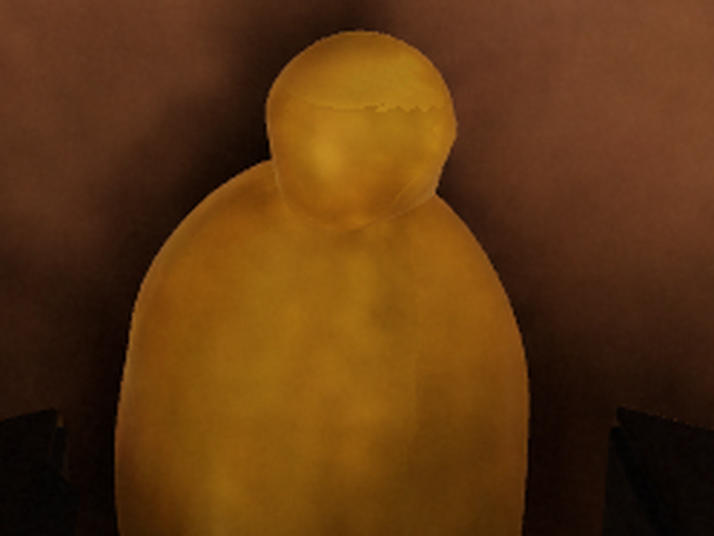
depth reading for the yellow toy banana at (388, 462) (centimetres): 12.2
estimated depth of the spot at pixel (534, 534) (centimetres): 15.1
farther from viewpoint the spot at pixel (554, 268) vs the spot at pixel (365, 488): spot at pixel (554, 268)
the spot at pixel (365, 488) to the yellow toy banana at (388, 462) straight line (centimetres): 0.2
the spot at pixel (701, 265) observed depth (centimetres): 14.4
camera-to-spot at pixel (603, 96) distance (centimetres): 14.0
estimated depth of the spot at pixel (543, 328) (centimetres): 14.6
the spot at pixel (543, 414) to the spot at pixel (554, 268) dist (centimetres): 1.1
